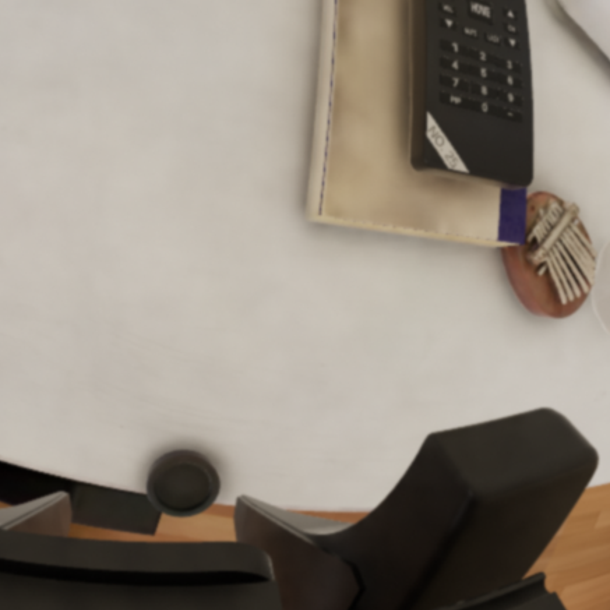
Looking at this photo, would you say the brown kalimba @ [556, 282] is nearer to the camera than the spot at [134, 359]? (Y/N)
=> N.
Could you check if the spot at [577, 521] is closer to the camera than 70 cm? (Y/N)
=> N.
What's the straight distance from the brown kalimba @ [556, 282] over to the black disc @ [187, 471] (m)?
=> The distance is about 0.193 m.
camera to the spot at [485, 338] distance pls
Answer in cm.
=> It's 26.2 cm away.
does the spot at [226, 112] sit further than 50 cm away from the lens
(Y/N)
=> N.
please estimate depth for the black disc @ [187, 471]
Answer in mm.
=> The black disc @ [187, 471] sits about 216 mm away.
